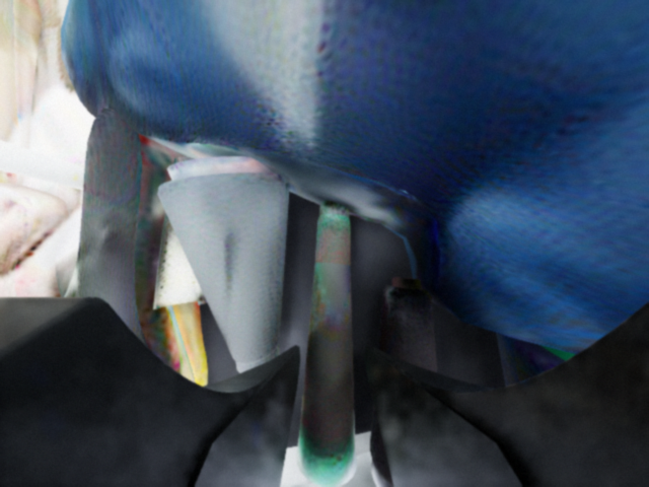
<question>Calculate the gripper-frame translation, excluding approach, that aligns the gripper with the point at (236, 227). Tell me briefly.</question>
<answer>About 4.3 cm left and 7.2 cm up.</answer>
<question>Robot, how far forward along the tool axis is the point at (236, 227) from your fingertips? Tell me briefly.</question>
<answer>0.6 cm along the approach axis.</answer>
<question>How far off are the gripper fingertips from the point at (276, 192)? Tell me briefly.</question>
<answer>9.1 cm from the fingertips.</answer>
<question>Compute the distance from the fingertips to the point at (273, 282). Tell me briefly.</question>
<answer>Around 5.1 cm, I'd say.</answer>
